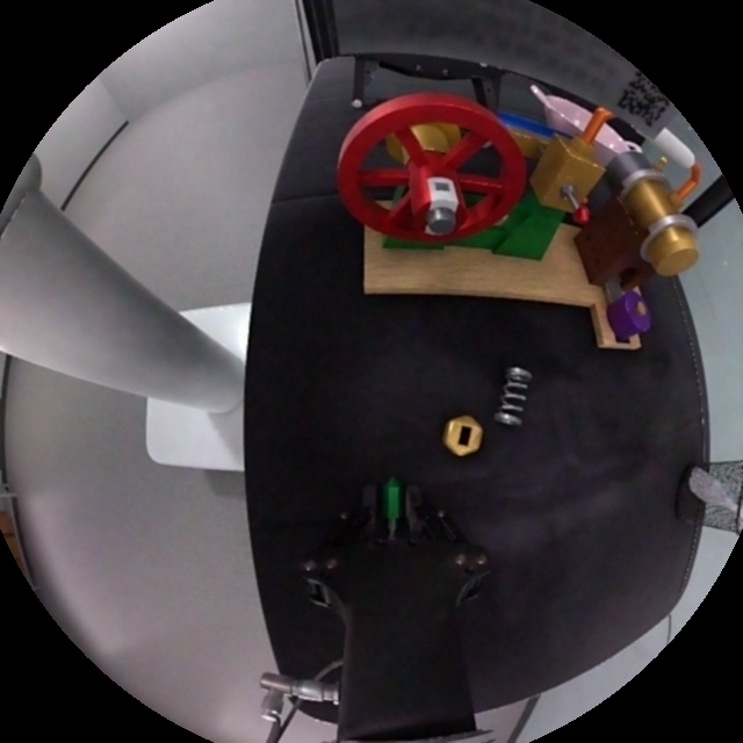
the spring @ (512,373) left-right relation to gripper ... right
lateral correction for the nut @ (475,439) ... right
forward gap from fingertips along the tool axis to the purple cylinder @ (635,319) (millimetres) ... 29
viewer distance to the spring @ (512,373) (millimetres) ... 183
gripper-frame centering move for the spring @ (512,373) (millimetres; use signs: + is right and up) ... [+88, +77]
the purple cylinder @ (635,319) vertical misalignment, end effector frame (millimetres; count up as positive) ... +127
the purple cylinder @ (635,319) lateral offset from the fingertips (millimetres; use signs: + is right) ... +220
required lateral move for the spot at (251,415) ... left
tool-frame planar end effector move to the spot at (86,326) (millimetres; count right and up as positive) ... [-326, +125]
